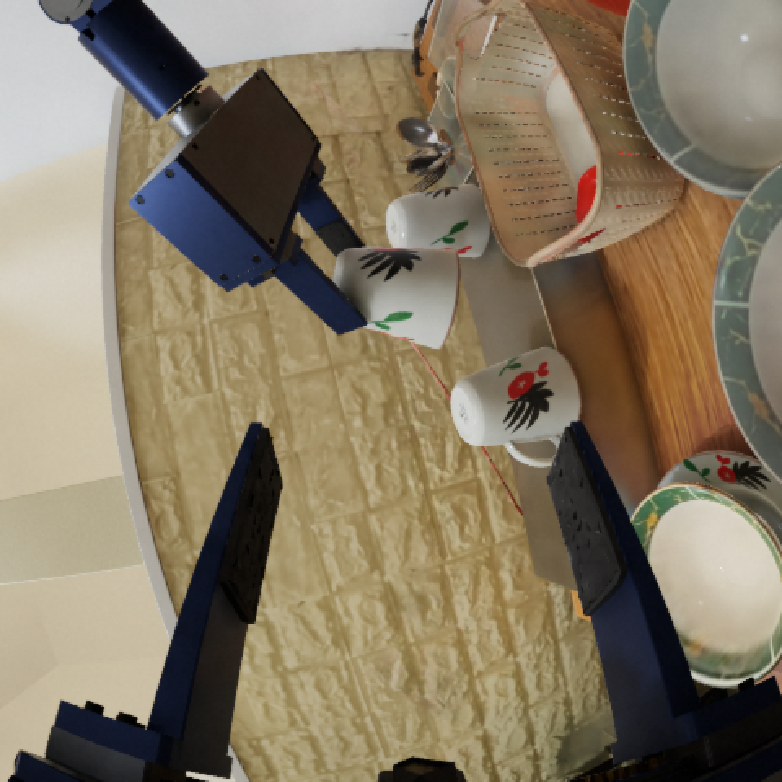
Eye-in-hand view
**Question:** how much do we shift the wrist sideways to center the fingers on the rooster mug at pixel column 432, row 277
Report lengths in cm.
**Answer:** 2.1 cm to the right, approximately.

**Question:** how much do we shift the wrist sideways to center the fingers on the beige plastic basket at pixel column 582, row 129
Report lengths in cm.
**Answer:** 17.9 cm to the right, approximately.

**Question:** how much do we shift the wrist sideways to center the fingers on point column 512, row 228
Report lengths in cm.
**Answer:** 10.2 cm to the right, approximately.

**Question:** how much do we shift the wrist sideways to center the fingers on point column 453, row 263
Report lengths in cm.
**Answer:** 3.8 cm to the right, approximately.

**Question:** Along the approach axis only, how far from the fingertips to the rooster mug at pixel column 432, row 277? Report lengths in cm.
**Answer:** About 20.6 cm, forward only.

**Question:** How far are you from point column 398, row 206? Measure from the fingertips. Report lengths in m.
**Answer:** roughly 0.341 m

